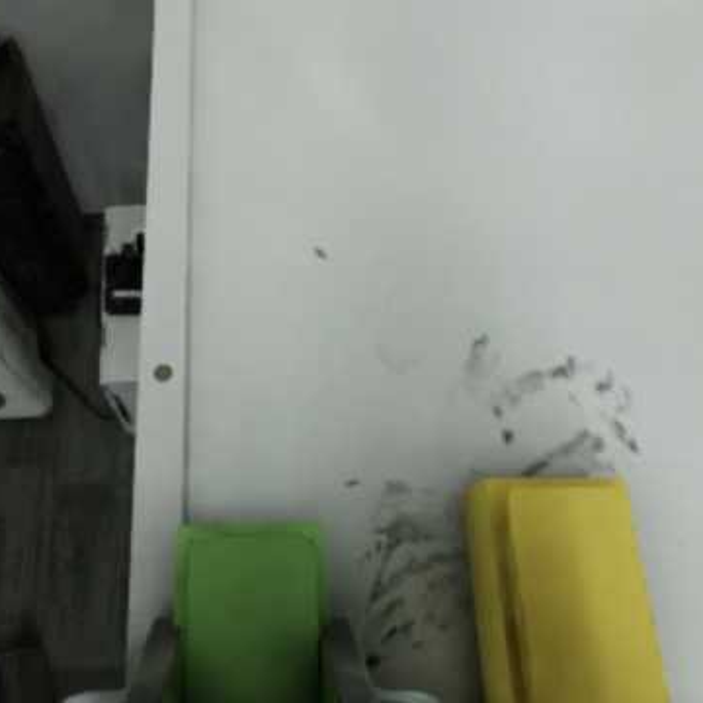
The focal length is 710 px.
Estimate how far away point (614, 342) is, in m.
0.195
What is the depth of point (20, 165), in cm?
127.5
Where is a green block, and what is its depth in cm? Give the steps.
Position in the image: (252, 573)
Endpoints: (173, 613), (329, 613)
Span in the image = 329 - 173 = 156 px
Real span ≈ 3.2 cm
Depth = focal length × real span / span in the image = 710 × 3.2 / 156 = 14.6 cm
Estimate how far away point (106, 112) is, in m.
1.491
